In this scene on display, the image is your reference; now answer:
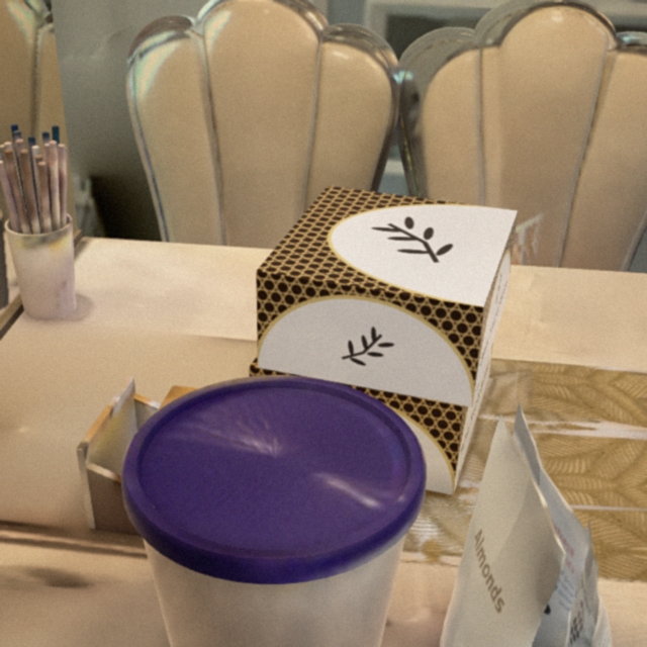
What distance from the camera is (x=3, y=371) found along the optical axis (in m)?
1.11

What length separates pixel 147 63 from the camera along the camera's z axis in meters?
1.58

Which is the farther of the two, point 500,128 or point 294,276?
point 500,128

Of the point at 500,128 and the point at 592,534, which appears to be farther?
the point at 500,128

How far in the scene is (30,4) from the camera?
1224mm

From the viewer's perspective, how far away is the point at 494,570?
656 mm

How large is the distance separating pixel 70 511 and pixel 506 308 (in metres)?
0.63

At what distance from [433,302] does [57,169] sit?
0.53m

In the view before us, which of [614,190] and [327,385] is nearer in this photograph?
[327,385]

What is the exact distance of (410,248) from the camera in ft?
3.03

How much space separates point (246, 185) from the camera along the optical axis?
1645mm

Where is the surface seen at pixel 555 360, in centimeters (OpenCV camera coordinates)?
(27.6, 4.4, 115.7)

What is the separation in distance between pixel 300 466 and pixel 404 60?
3.410ft

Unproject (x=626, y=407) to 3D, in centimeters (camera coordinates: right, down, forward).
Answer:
(33.3, 9.3, 106.8)

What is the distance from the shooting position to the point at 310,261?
2.938ft

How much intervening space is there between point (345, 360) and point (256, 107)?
0.81 m

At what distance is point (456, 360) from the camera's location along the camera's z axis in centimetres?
85.8
